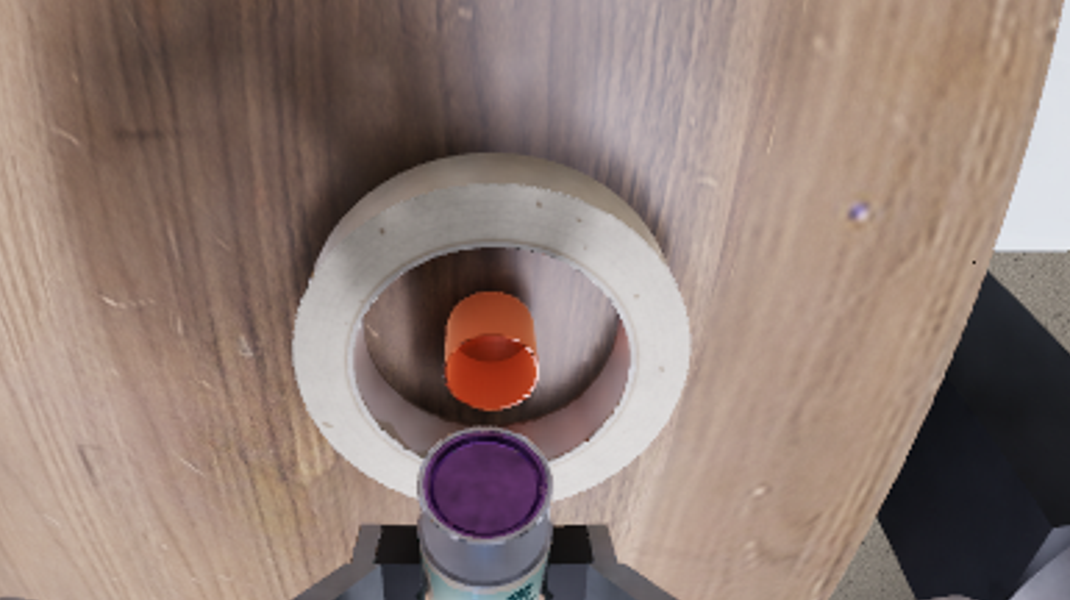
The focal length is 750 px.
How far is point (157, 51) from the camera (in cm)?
18.3
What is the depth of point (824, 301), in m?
0.227
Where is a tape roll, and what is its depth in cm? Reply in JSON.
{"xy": [648, 293], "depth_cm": 19.8}
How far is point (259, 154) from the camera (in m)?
0.200
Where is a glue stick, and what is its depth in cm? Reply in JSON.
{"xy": [465, 548], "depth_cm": 12.5}
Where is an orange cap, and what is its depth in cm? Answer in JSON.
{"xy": [482, 343], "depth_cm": 23.2}
